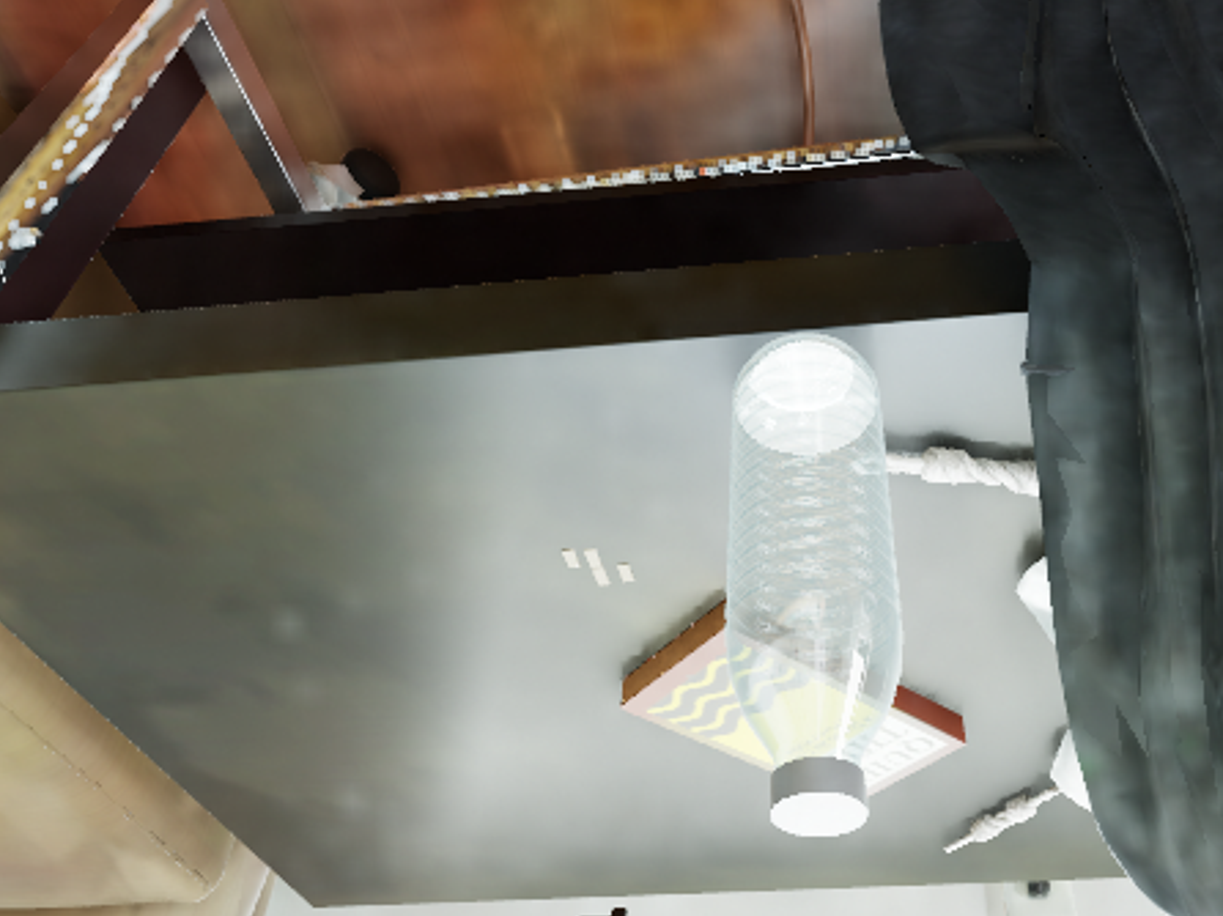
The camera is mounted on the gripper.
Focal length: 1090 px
Does the clear bottle @ (x=780, y=593) fit in 31 millimetres of space side to side?

nope

Calculate the distance from the clear bottle @ (x=780, y=593) to the white cord @ (x=963, y=473). Give it in mm.

Approximately 164 millimetres.

Which object has the greater depth, the white cord @ (x=963, y=473) or the clear bottle @ (x=780, y=593)?

the white cord

